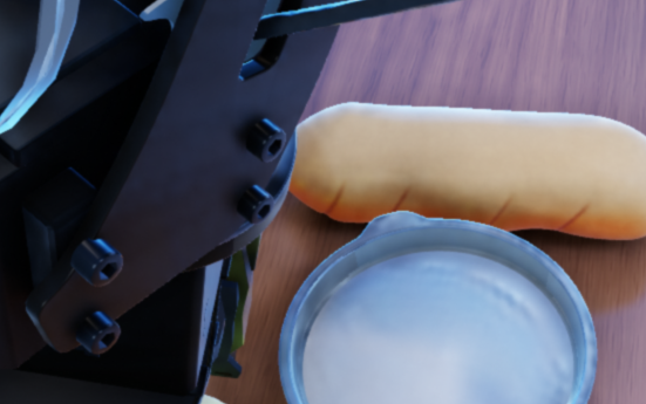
From this vantage point, how far off is the surface at 141,149, in centimetres?

9.9 centimetres.

From this vantage point, how far off is the surface at 320,399, in centimetres?

23.2 centimetres.

From this vantage point, how far off is the surface at 481,283, in centimetres?

24.6 centimetres.

From this vantage point, how far off is the surface at 198,364, in centimetres?

16.6 centimetres.

From this vantage point, how far off is the surface at 378,254, in centimetres?

25.3 centimetres.

